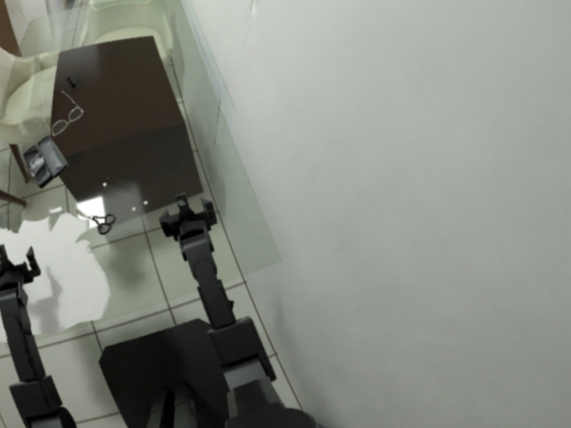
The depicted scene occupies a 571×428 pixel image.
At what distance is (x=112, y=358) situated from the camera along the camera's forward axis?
0.968 metres

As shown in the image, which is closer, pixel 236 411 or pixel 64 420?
pixel 236 411

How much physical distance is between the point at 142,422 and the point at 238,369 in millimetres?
910

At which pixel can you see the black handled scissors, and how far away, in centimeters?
[94, 217], 71.0 centimeters

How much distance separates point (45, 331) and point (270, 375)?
657mm

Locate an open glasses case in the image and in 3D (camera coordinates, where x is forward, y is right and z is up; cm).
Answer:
(53,155), at (70.6, -80.0, 20.2)

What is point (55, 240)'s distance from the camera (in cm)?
63.3

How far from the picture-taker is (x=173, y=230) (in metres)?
0.655

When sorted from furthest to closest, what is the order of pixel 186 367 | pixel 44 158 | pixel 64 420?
pixel 186 367 → pixel 44 158 → pixel 64 420

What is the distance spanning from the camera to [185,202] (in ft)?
2.000

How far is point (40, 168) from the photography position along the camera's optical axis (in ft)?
2.176

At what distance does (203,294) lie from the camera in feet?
1.827

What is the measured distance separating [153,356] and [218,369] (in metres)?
0.310

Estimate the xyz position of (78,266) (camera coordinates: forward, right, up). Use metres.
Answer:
(0.640, -0.604, -0.153)

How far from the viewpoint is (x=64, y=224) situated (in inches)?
26.16

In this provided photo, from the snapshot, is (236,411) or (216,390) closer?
(236,411)

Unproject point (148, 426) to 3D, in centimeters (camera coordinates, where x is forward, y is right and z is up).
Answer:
(57.3, -40.2, -62.4)

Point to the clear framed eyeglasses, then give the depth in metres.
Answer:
(60, 124), 0.728 metres

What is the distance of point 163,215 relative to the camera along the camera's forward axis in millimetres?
667

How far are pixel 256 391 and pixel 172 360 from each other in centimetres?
93.7
